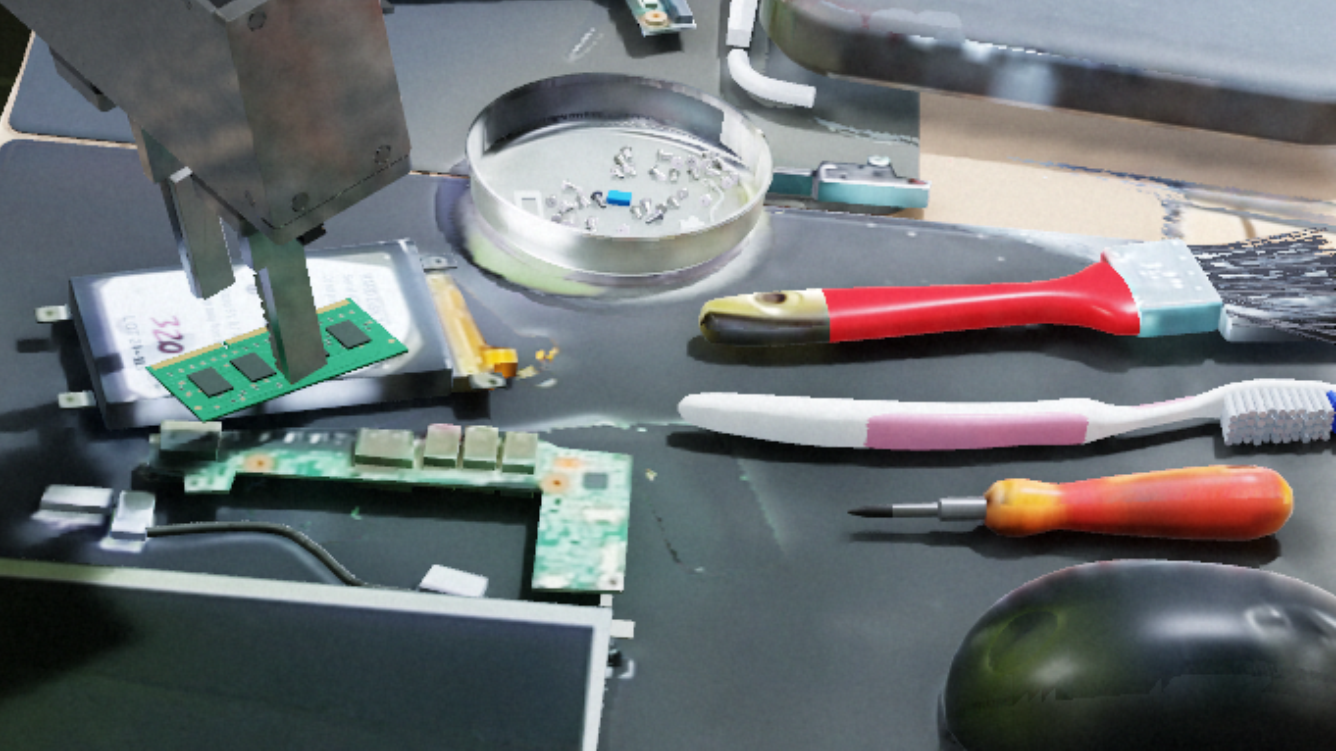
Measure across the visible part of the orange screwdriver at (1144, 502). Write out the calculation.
Physical size ≈ 9.7 cm
Opposite edges: (934, 502), (1292, 502)
Apparent size = 1292 - 934 = 358 px
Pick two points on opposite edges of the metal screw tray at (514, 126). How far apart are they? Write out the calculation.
Physical size ≈ 9.1 cm
Opposite edges: (471, 174), (772, 174)
Apparent size = 772 - 471 = 301 px
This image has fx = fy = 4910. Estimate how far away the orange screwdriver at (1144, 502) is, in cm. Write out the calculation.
Depth = focal length · physical size / apparent size = 4910 · 9.7 / 358 = 133.0 cm
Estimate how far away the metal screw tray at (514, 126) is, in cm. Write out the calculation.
Depth = focal length · physical size / apparent size = 4910 · 9.1 / 301 = 148.4 cm
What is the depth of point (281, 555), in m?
1.308
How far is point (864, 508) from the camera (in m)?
1.329
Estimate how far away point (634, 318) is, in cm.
141.2
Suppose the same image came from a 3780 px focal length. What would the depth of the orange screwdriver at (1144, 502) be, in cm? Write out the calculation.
Depth = focal length · physical size / apparent size = 3780 · 9.7 / 358 = 102.4 cm
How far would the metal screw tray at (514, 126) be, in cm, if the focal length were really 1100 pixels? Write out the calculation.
Depth = focal length · physical size / apparent size = 1100 · 9.1 / 301 = 33.3 cm
